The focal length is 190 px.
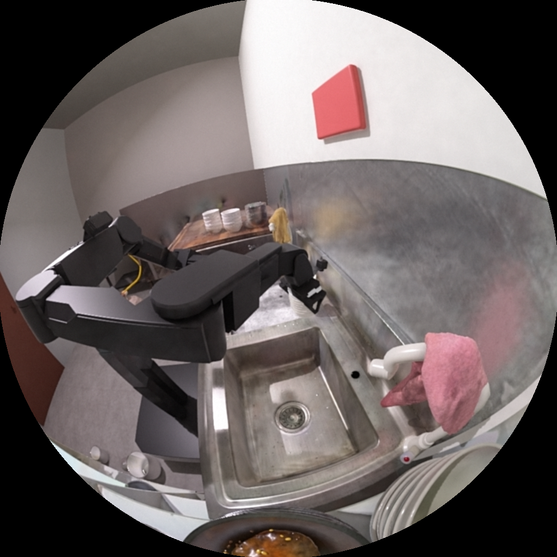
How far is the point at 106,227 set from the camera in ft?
1.117

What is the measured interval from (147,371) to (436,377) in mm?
939

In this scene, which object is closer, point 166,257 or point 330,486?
point 330,486

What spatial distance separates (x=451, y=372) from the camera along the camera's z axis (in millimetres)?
110

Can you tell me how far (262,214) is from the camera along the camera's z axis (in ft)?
3.717

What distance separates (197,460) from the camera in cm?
59.6

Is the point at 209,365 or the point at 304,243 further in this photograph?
the point at 304,243

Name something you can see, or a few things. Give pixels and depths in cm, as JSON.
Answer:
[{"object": "sink basin", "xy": [249, 397], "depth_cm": 56.7}, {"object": "silver sink strainer plug", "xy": [290, 413], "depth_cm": 52.6}, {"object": "white tap spout", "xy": [383, 367], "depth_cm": 19.0}, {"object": "pink towel", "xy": [442, 372], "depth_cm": 11.5}, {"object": "red slab", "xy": [344, 88], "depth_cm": 26.2}]

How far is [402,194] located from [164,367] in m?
1.424

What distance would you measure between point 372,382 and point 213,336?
404 millimetres

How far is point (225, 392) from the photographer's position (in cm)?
42.2

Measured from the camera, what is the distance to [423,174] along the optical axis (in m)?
0.215

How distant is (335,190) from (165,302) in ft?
1.741

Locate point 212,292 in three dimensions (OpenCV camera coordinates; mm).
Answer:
(-75, 16, 212)

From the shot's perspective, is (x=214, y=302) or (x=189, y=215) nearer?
(x=214, y=302)

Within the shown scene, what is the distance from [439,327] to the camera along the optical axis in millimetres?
250

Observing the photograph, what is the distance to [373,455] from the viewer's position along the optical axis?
0.791ft

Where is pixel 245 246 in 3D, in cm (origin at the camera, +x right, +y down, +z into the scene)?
(-20.1, -19.5, 116.0)
